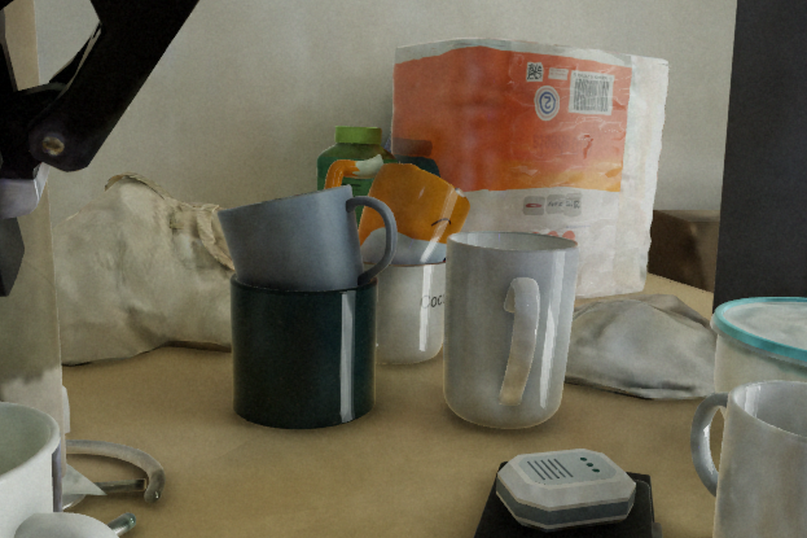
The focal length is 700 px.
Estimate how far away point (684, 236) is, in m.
1.109
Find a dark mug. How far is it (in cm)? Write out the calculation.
Position in the image: (281, 333)
Edge pixels: (232, 350), (375, 353)
Apparent size = √((375 − 232)² + (353 − 350)²) = 143 px
Physical size ≈ 9.3 cm
Depth = focal length × physical size / apparent size = 700 × 9.3 / 143 = 45.5 cm
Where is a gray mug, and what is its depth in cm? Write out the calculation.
Position in the image: (316, 258)
Edge pixels: (232, 259), (396, 226)
Apparent size = √((396 − 232)² + (259 − 226)²) = 167 px
Physical size ≈ 10.6 cm
Depth = focal length × physical size / apparent size = 700 × 10.6 / 167 = 44.4 cm
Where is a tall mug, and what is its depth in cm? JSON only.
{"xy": [534, 297], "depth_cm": 39.8}
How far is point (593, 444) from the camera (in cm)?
44.9
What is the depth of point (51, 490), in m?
0.211
